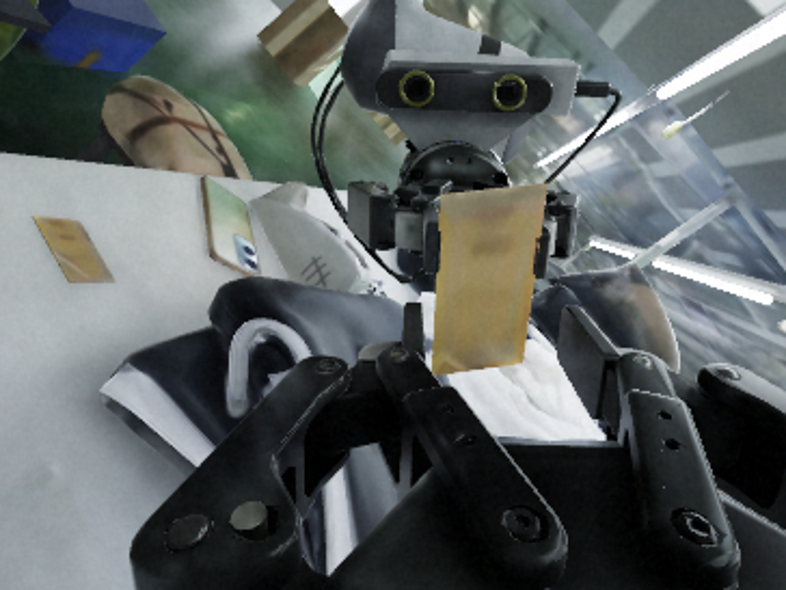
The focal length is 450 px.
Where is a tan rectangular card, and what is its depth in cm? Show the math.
Position in the image: (491, 253)
Edge pixels: (484, 369), (493, 188)
Size in the image = √((493 - 484)² + (369 - 188)²) = 181 px
True size ≈ 7.5 cm
Distance = focal length × true size / size in the image = 450 × 7.5 / 181 = 18.6 cm
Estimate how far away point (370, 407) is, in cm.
11.2
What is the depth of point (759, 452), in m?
0.109
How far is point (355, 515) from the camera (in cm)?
31.7
